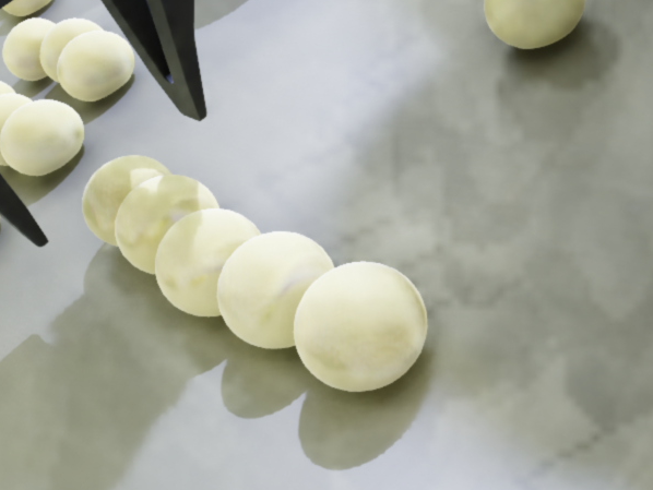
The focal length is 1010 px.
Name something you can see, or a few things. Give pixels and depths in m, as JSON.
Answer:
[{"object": "dough ball", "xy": [114, 63], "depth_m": 0.438}]

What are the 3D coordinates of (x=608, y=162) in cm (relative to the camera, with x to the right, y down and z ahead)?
(7.6, -2.2, 27.3)

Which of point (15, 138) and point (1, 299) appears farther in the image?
point (15, 138)

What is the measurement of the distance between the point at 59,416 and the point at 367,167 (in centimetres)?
12.0

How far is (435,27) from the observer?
14.58 inches

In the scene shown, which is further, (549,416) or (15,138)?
(15,138)

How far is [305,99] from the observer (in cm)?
37.0

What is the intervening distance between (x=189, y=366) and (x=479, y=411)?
0.298 ft

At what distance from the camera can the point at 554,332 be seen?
0.235m

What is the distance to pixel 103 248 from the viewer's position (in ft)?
1.146

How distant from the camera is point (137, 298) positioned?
0.317m

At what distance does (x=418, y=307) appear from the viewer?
0.238m

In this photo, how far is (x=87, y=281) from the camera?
1.107ft

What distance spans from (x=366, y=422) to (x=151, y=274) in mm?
113

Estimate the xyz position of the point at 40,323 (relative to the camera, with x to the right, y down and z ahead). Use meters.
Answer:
(-0.093, 0.026, 0.329)

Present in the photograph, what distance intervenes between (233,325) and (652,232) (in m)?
0.107

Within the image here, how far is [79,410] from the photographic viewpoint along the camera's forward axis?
286 mm

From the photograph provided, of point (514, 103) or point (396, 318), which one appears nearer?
point (396, 318)
